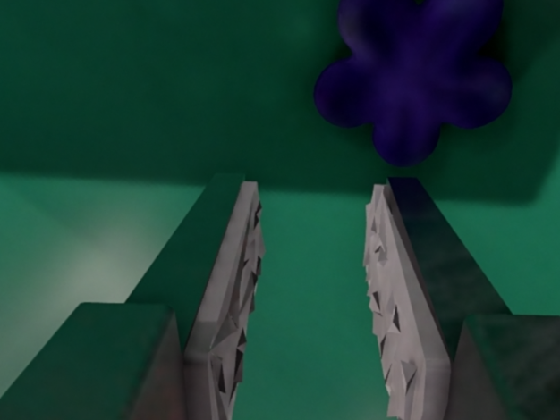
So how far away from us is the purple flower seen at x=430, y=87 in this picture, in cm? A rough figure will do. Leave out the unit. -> 8
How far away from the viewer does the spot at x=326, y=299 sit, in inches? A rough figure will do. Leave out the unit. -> 5
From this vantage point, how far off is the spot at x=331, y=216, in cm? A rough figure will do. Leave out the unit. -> 10
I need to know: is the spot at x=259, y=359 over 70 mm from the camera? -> yes
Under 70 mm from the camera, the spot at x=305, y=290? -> no
